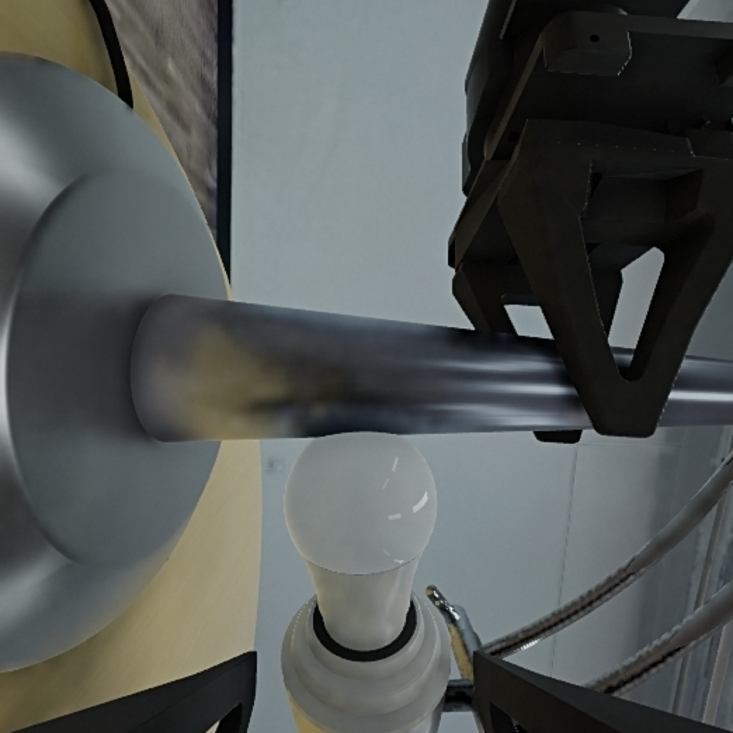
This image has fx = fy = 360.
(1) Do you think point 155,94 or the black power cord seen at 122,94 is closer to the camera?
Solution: The black power cord seen at 122,94
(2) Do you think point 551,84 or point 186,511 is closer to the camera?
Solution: Point 551,84
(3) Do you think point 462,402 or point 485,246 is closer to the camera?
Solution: Point 462,402
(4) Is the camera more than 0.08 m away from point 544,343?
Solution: Yep
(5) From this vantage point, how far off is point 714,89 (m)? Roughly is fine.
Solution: 0.10 m
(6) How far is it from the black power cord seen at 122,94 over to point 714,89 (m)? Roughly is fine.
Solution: 0.18 m
